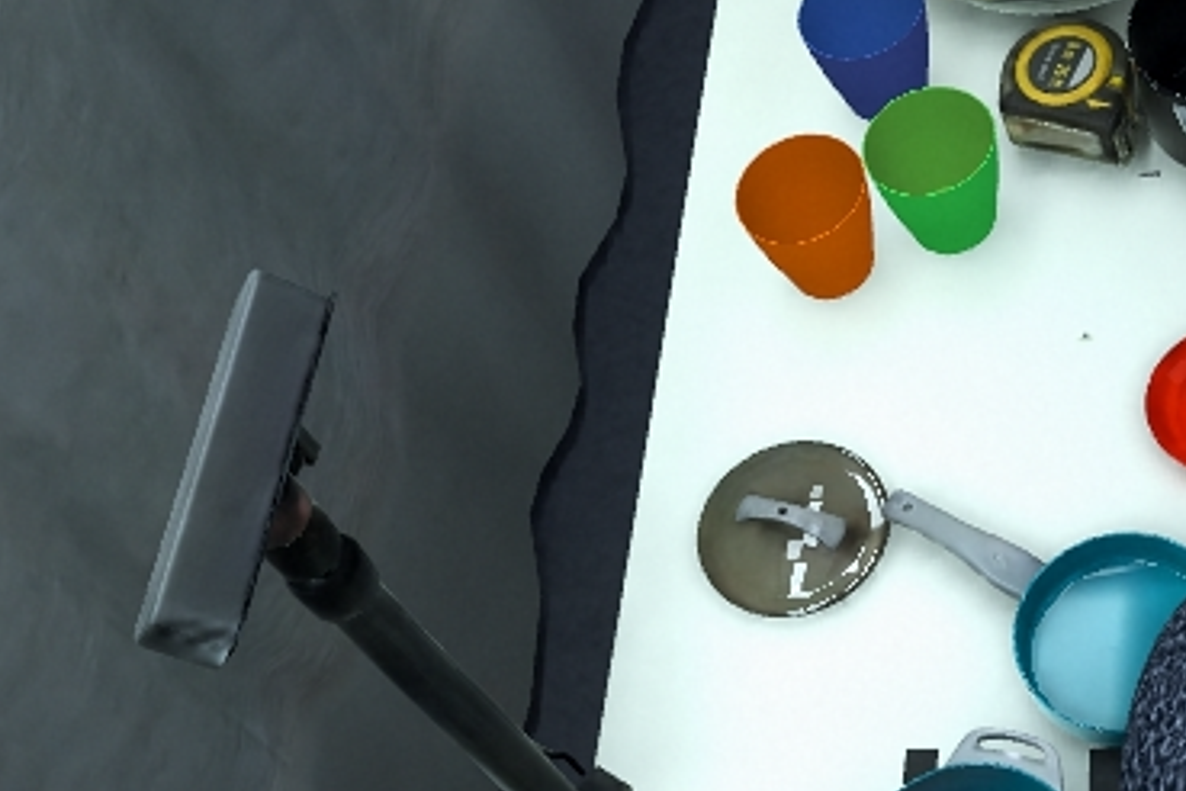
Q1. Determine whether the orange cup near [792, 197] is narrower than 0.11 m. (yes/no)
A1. yes

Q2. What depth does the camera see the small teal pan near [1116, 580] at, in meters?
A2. around 1.18 m

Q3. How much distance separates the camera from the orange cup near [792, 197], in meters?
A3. around 1.33 m

